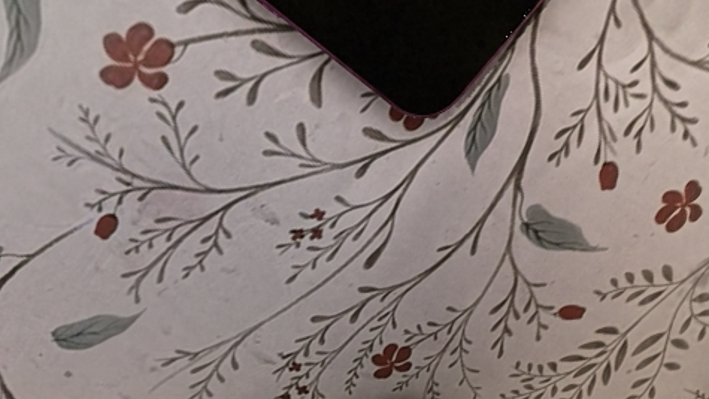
- In the actual world, the spot at column 330, row 85 is how far from the spot at column 593, row 156? Round it.
- 8 centimeters.
- Depth to the spot at column 464, row 384, please. Round it.
- 23 centimeters.
- How far back from the spot at column 330, row 85 is the spot at column 490, row 304 along the optical axis? Round it.
- 4 centimeters.
- I need to know if the spot at column 593, row 156 is closer than 10 centimeters to the camera.
- No.
- Where along the depth axis is the spot at column 464, row 79, counting from the camera? Round it.
- 17 centimeters.
- At what distance from the camera does the spot at column 366, row 56 appear? Round it.
- 17 centimeters.
